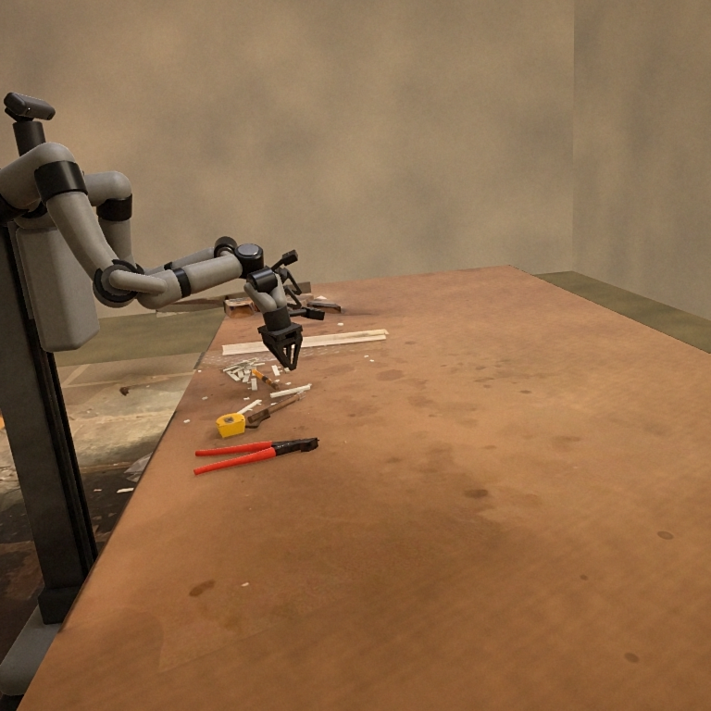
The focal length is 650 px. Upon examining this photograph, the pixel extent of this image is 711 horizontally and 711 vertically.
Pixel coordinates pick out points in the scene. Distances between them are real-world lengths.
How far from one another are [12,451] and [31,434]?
6.6 cm

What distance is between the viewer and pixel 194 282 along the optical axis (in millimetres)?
1357

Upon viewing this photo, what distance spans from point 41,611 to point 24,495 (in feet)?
1.036

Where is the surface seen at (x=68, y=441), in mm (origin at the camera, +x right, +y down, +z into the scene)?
(-733, 218, 1665)

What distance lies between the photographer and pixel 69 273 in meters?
1.471

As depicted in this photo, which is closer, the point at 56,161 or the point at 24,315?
the point at 56,161

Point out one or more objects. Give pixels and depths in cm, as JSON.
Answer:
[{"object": "yellow tape measure", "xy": [232, 425], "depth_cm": 124.1}, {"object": "red handled cutting pliers", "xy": [265, 453], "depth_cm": 112.6}, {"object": "cream moulding strip", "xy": [346, 340], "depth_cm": 182.1}]

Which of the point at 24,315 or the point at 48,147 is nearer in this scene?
the point at 48,147

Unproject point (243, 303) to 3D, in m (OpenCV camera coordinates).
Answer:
(-0.396, -0.184, 2.299)

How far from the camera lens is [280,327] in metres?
1.408

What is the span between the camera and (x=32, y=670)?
5.082 ft

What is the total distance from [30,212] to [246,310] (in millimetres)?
959

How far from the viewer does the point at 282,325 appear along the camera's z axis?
1409mm

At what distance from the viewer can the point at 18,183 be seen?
1.276m

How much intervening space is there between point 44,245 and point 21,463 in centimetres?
54.7

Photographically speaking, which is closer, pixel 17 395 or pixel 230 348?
pixel 17 395

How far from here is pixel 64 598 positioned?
1668 mm

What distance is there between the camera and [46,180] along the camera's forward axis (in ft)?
4.108
